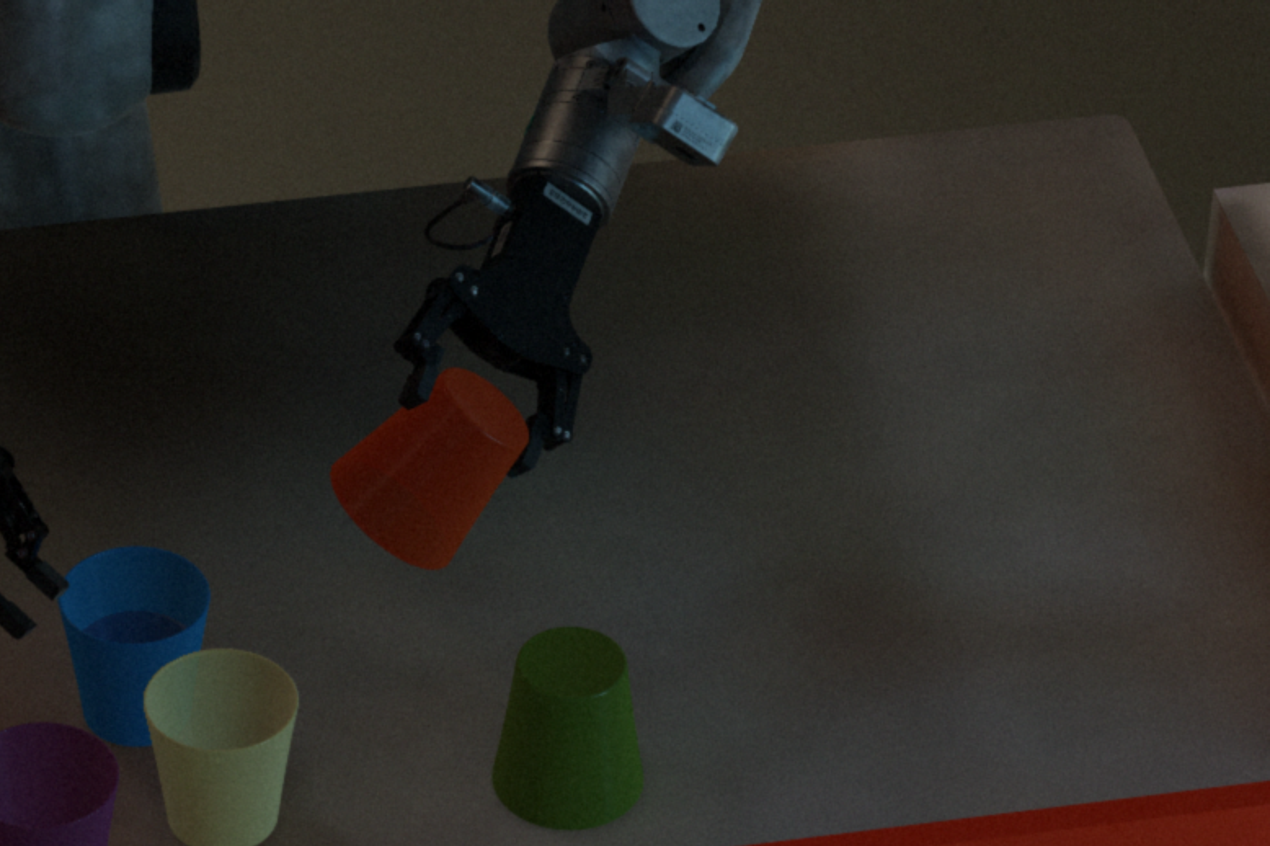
**Whats the length of the green plastic cup located at (562,778)
[m] Number only.**
0.10

**i need the depth for the green plastic cup located at (562,778)
[m] Number only.**
2.93

**In the real world, how wide is the orange plastic cup located at (474,425)? [m] Number only.**
0.07

**Say the depth of the yellow plastic cup located at (198,719). [m] Number only.**
2.95

**Guess the length of the orange plastic cup located at (474,425). [m] Number only.**
0.10

**i need the depth for the orange plastic cup located at (474,425)
[m] Number only.**
2.91

**Would a 0.038 m slot accommodate the green plastic cup located at (562,778) widthwise? Reply YES or NO.**
NO.

